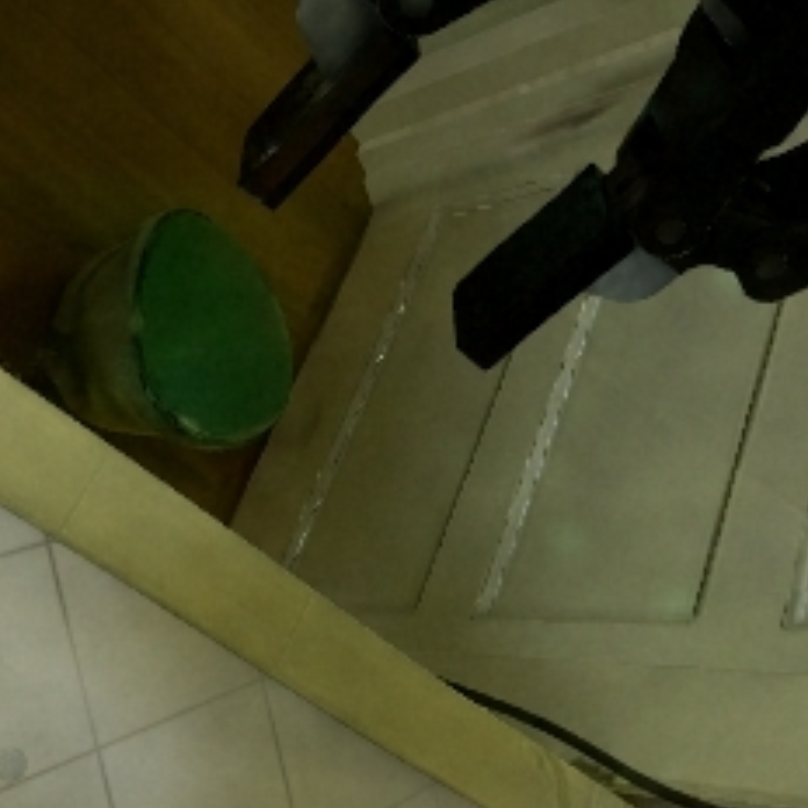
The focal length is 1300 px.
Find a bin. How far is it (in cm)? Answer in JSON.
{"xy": [120, 350], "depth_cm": 152.1}
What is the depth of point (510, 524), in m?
1.424
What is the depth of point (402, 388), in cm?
173.7
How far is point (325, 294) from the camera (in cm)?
199.5
